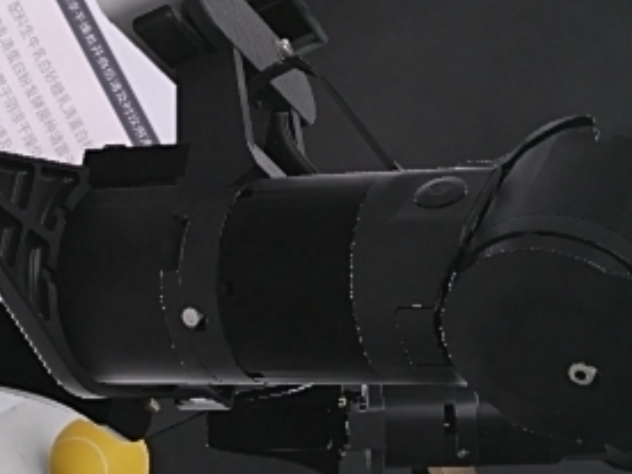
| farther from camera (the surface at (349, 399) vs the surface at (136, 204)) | The surface at (349, 399) |
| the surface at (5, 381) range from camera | 64.6 cm |
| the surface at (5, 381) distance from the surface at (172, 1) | 15.0 cm |
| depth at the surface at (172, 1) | 56.5 cm |
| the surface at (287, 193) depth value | 54.3 cm |
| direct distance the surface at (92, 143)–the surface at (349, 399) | 43.2 cm |
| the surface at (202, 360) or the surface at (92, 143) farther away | The surface at (92, 143) |
